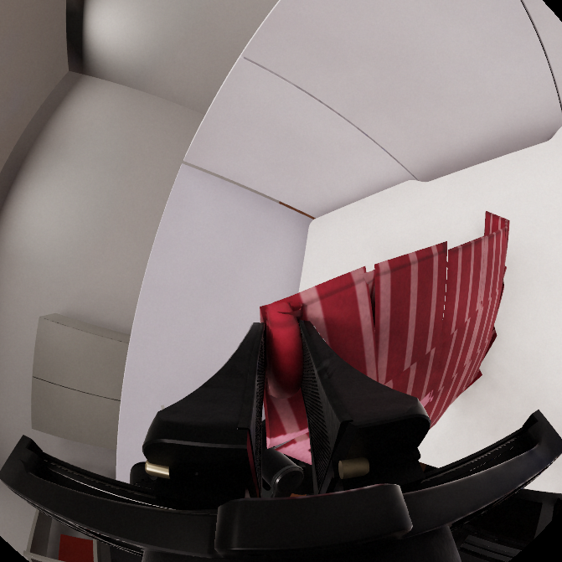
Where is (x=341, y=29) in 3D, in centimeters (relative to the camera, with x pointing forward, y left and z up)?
(24.3, -9.2, 35.3)

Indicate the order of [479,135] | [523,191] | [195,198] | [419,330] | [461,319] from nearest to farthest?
[419,330]
[461,319]
[523,191]
[479,135]
[195,198]

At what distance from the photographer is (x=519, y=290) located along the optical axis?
0.300 metres

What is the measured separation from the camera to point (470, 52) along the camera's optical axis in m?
0.205

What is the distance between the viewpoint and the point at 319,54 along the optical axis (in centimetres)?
29.6

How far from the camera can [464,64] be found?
23.1 cm

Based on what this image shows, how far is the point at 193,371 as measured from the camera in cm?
64.2

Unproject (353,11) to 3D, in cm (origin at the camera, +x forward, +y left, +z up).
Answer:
(20.8, -10.4, 35.8)

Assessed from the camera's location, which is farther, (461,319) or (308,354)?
(461,319)

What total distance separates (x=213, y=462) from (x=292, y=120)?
21.66 inches

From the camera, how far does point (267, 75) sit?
0.353 meters

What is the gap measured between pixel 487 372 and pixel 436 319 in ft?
0.973

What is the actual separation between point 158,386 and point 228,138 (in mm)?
637

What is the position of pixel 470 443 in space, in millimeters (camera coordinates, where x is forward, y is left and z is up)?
(295, -312, -270)

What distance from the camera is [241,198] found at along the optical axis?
754mm

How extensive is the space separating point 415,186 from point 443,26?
0.378m

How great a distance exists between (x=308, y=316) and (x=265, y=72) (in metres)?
0.436

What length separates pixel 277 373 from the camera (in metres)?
0.099

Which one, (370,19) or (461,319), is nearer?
(461,319)

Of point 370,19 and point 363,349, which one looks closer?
point 363,349

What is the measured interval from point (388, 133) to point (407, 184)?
0.515 feet

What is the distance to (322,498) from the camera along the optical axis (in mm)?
21

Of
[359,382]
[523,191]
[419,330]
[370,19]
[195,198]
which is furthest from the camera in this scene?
[195,198]
